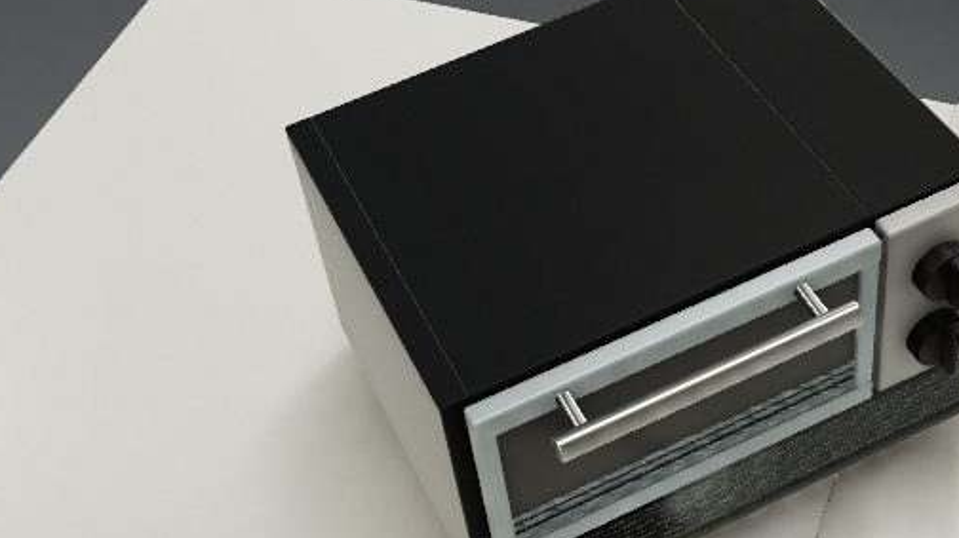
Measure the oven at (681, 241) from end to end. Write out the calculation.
True size ≈ 32.1 cm
Endpoints: (374, 389), (939, 118)
Size in pixels = sqrt((939 - 374)^2 + (389 - 118)^2) = 627 px
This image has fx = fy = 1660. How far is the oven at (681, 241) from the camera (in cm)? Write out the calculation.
Depth = focal length * true size / size in pixels = 1660 * 32.1 / 627 = 85.0 cm
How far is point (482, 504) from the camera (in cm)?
80.2
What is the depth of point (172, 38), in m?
1.25
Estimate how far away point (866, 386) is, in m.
0.85
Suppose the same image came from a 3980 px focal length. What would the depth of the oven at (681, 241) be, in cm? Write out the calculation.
Depth = focal length * true size / size in pixels = 3980 * 32.1 / 627 = 203.8 cm
